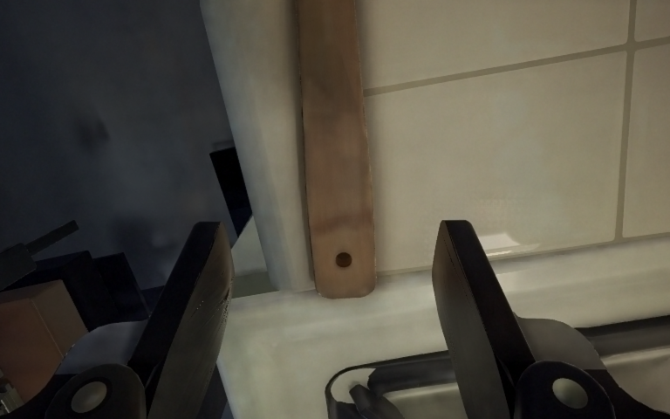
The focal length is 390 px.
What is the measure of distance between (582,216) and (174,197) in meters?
1.118

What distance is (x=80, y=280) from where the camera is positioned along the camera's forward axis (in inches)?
35.36

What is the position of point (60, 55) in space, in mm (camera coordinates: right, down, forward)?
(-714, -401, 1005)

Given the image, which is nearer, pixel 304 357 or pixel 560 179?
pixel 560 179

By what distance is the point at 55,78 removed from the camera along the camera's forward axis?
102.4 cm

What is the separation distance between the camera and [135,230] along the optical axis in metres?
1.160

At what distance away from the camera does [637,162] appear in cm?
15.6

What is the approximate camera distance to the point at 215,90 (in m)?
1.027

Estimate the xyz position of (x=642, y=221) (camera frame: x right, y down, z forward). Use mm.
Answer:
(130, 5, 164)

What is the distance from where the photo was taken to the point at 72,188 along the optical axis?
3.675ft

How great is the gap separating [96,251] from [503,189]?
1.307 meters

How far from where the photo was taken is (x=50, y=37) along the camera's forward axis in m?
0.991

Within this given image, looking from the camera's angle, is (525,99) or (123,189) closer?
(525,99)

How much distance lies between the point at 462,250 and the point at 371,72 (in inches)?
3.56

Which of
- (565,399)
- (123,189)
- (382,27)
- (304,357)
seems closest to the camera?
(565,399)

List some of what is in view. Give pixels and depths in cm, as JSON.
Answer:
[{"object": "burner grate", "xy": [403, 370], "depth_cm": 18.9}, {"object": "wooden spoon", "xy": [345, 215], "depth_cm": 15.6}]

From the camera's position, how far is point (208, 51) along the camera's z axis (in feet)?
3.271
